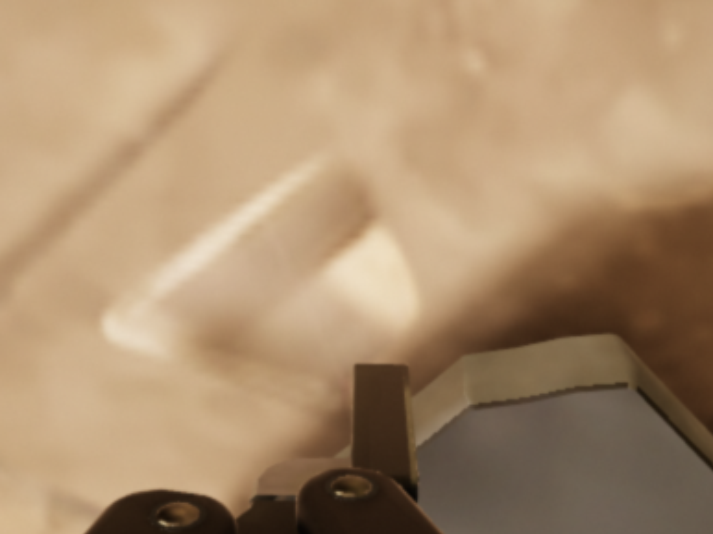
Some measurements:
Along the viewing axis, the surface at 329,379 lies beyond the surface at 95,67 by 35 millimeters.
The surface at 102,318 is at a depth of 244 millimeters.
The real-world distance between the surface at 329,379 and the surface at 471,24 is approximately 87 millimeters.
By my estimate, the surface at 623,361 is 208 millimeters from the camera.
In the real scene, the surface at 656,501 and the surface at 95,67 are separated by 139 millimeters, point to point.
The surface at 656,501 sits 217 millimeters from the camera.
